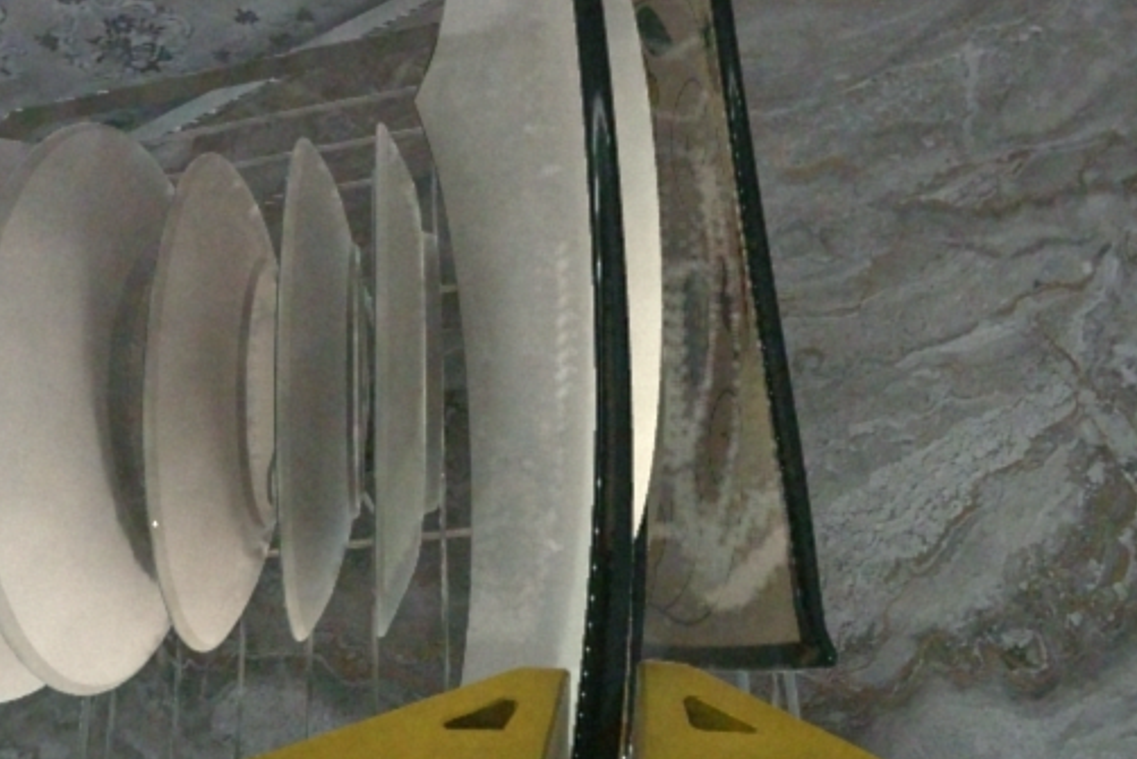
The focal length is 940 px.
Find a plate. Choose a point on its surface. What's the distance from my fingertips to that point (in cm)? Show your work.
Where the fingertips would meet: at (598, 711), depth ≈ 9.0 cm
Plate: at (327, 336), depth ≈ 28.9 cm
Forward = object depth − fingertip depth = 28.9 − 9.0 = 19.9 cm
Right of the fingertips ≈ -8.6 cm
Down from the fingertips ≈ -1.7 cm
Total distance = √(forward² + right² + down²) = √(19.9² + (-8.6)² + (-1.7)²) = 21.7 cm
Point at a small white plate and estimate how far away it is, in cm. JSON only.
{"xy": [204, 490], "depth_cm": 28.7}
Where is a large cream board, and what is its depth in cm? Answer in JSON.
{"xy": [508, 78], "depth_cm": 24.0}
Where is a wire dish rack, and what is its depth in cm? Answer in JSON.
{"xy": [10, 123], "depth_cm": 40.6}
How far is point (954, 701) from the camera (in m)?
0.356
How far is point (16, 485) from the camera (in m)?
0.260
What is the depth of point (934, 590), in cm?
37.0
